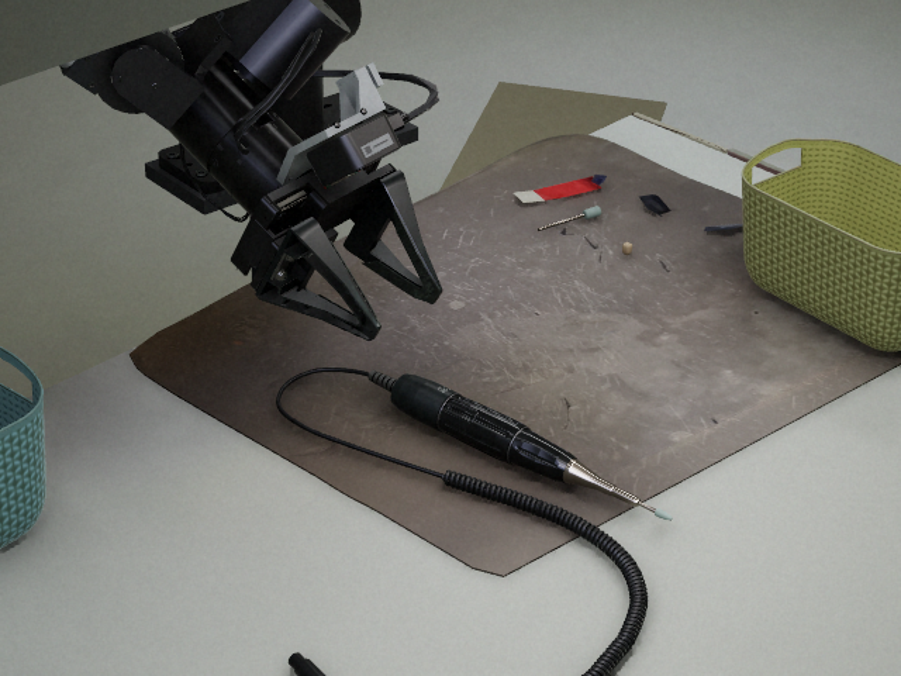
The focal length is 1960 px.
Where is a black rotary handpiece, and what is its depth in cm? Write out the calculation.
Position in the image: (454, 418)
Endpoints: (512, 464), (529, 428)
Apparent span = sqrt((529 - 512)^2 + (464 - 428)^2) = 40 px
Real span: about 2.5 cm
Distance = focal length * real span / apparent span = 1960 * 2.5 / 40 = 122.5 cm
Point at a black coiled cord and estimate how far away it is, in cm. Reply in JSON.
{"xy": [627, 569], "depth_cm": 111.1}
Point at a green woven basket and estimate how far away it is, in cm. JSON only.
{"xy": [798, 251], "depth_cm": 133.3}
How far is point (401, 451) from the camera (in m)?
1.217
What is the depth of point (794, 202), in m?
1.423
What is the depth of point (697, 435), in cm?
124.0
